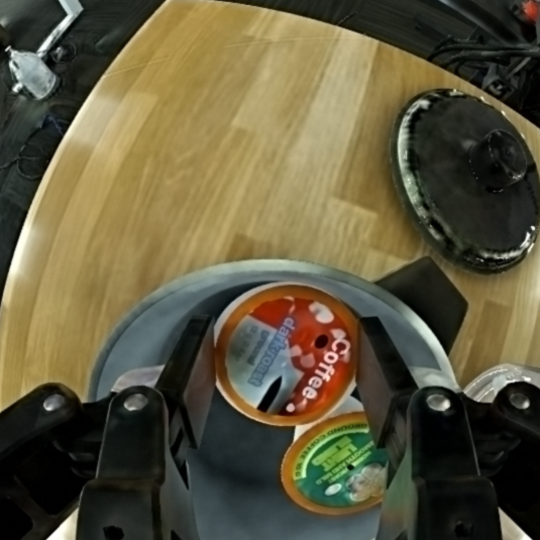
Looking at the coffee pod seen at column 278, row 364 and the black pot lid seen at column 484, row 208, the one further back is the black pot lid.
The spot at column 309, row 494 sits 9 centimetres from the camera.
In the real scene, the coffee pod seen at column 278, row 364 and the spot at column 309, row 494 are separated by 6 centimetres, point to point.
